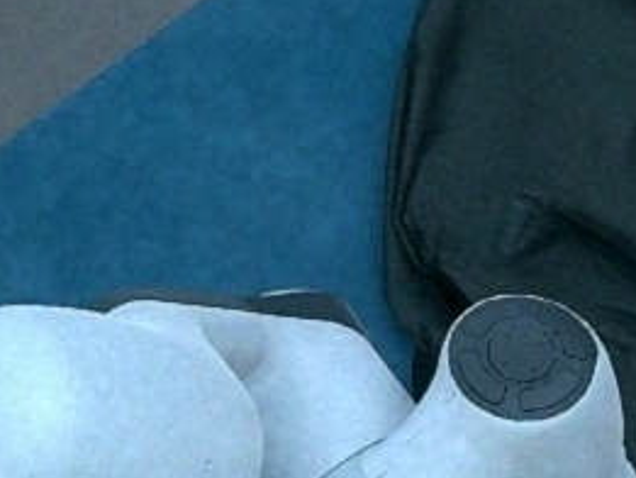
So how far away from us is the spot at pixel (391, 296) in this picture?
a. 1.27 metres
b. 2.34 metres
b. 2.34 metres

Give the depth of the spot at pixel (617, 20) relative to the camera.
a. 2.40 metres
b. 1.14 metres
a. 2.40 metres

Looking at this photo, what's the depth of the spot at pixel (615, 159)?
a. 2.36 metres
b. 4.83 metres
a. 2.36 metres

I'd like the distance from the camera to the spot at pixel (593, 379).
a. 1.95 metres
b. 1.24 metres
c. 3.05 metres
a. 1.95 metres

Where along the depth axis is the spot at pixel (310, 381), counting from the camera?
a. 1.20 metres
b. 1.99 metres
b. 1.99 metres

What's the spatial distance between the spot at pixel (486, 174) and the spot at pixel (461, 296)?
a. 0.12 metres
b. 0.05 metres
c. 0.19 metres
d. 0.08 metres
d. 0.08 metres

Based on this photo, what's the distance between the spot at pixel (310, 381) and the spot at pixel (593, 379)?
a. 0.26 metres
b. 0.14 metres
b. 0.14 metres

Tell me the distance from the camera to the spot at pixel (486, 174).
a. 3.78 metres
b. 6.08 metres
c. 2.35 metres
c. 2.35 metres

